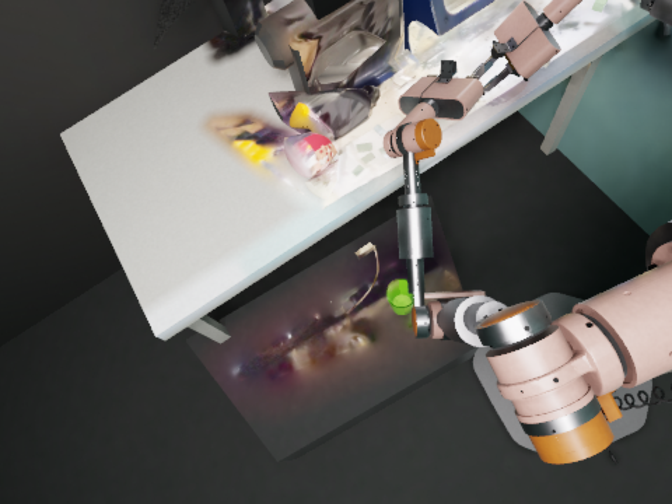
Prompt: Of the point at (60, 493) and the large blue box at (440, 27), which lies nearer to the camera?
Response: The large blue box at (440, 27), I think.

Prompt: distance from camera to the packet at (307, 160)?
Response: It's 1.14 m away.

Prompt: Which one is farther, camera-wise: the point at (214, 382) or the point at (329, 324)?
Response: It's the point at (214, 382).

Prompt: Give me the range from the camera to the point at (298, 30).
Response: About 1.06 m from the camera.

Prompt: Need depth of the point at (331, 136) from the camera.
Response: The depth is 1.18 m.

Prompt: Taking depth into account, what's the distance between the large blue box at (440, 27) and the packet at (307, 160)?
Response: They're about 0.40 m apart.

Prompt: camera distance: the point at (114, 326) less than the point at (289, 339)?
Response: no

